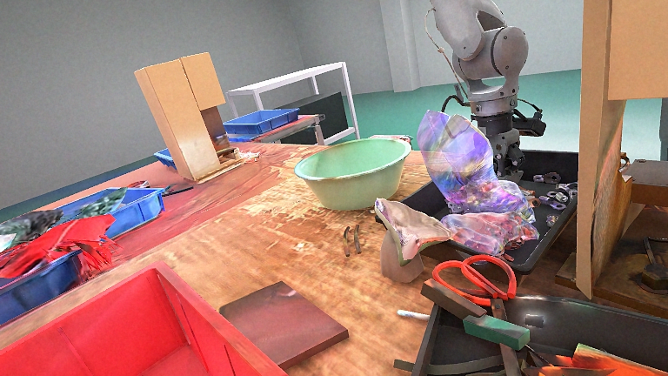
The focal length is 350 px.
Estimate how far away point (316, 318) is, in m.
0.47
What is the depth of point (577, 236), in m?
0.40
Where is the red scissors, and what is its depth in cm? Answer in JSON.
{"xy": [472, 273], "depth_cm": 40.7}
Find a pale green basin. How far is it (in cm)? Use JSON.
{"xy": [363, 170], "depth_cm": 93.4}
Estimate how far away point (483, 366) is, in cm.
33.2
